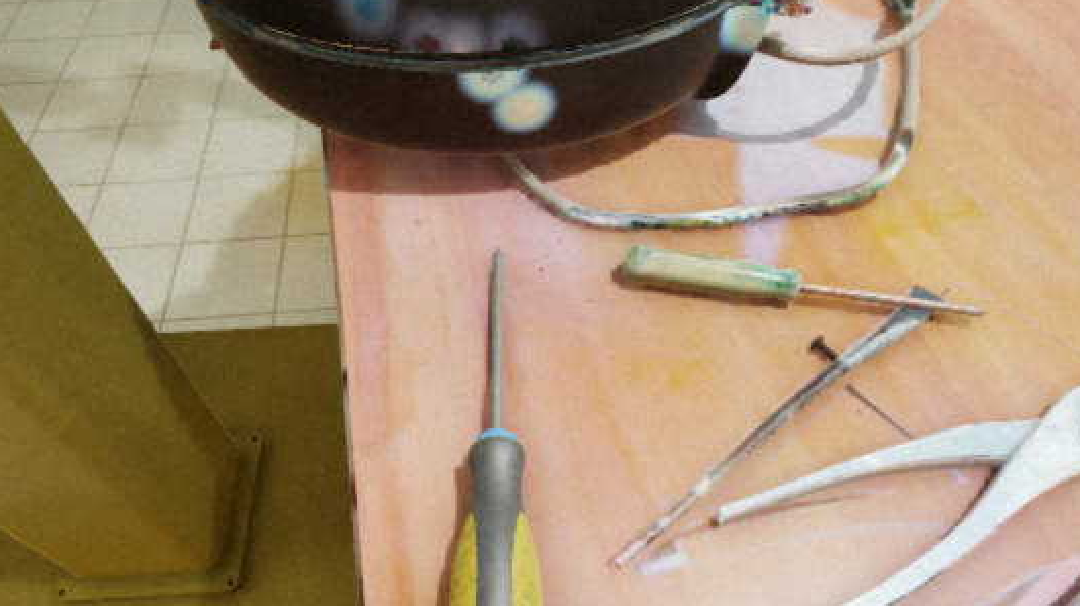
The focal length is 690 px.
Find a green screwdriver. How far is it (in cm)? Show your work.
Position in the image: (770, 280)
Opposite edges: (622, 261), (986, 311)
Apparent span = √((986 − 622)² + (311 − 261)²) = 367 px
Physical span ≈ 14.8 cm
Distance from the camera = focal length × physical span ÷ apparent span = 690 × 14.8 ÷ 367 = 27.8 cm
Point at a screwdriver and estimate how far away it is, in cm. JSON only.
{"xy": [511, 600], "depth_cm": 19.5}
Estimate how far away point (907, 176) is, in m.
0.339
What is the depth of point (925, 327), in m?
0.285
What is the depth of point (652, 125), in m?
0.363
